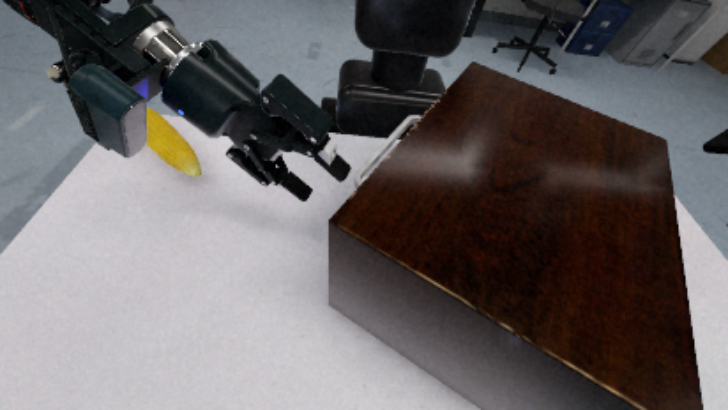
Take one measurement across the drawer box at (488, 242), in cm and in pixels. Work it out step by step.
Real size ≈ 26.0 cm
Endpoints: (355, 189), (692, 325)
Size in pixels = √((692 − 355)² + (325 − 189)²) = 363 px
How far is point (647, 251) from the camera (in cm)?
21.9
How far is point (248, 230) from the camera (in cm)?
41.4
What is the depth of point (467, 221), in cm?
21.2
